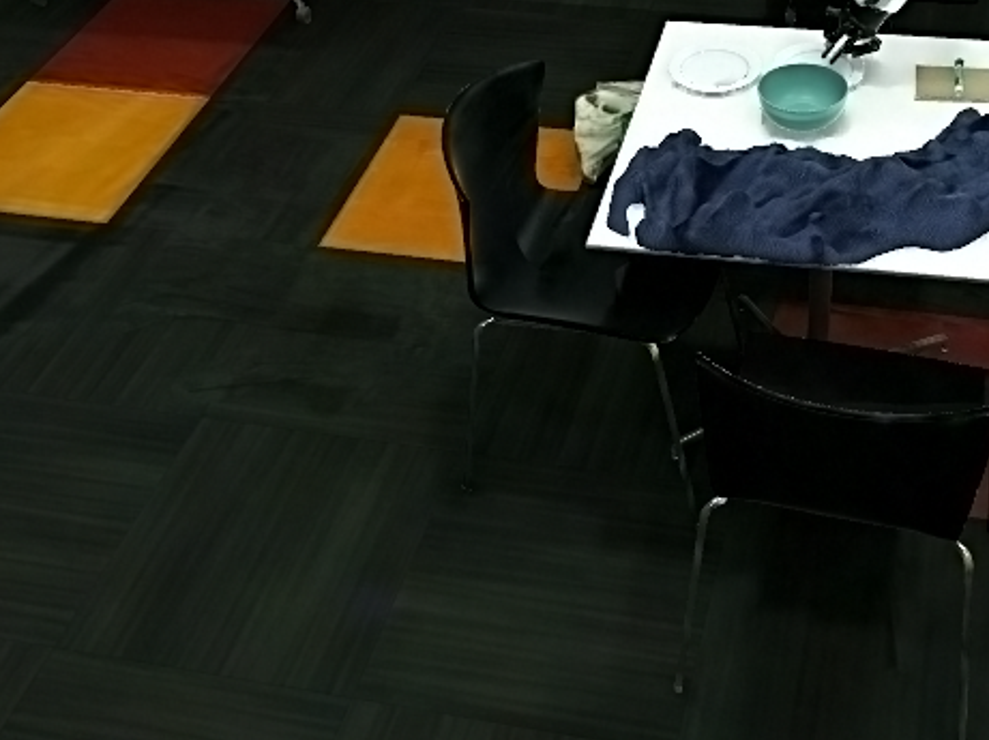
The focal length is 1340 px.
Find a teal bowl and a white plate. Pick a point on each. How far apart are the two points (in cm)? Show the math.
Teal bowl: pixel (788, 104), depth ≈ 259.3 cm
White plate: pixel (706, 76), depth ≈ 268.1 cm
Difference in the image plane ≈ 17.1 cm
Depth difference = 268.1 - 259.3 = 8.8 cm
Straight-line distance = √(difference in the image plane² + depth difference²) = √(17.1² + 8.8²) = 19.2 cm
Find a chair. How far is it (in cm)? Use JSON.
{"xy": [578, 288], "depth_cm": 266.2}
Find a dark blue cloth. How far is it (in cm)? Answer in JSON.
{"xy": [812, 198], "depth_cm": 228.2}
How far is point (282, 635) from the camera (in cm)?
259.1
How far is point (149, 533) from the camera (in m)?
2.79
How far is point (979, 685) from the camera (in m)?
2.46
